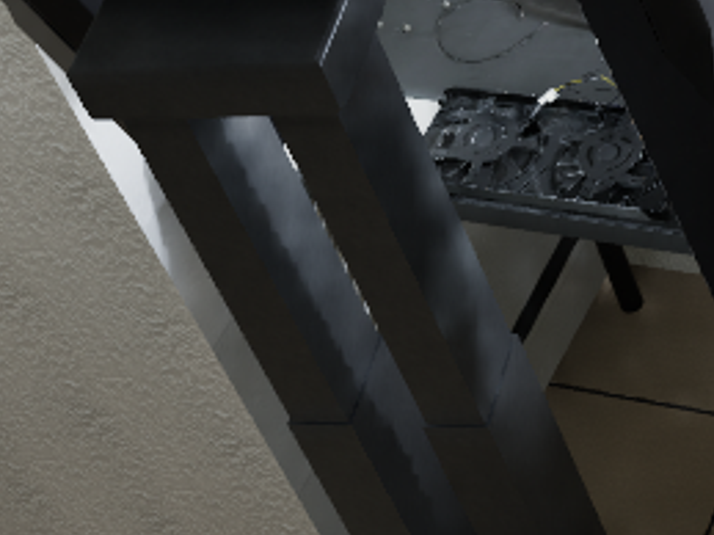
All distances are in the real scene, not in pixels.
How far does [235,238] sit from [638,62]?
10.33 inches

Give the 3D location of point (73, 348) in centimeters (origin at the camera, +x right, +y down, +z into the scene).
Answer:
(-26.5, 7.5, 240.9)

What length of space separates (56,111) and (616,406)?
90.9cm

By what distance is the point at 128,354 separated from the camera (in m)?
2.367

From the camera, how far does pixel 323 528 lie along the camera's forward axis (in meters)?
2.487

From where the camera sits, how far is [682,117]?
1.441m

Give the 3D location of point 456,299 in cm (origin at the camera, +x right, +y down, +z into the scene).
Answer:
(6.0, 1.9, 153.6)

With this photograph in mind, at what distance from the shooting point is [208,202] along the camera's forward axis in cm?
148.0

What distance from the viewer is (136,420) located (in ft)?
8.095

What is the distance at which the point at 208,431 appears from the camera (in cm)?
241.6

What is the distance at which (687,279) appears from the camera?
2.858 metres

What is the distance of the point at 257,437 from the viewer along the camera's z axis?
2.379 meters

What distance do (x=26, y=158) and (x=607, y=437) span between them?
2.772 ft
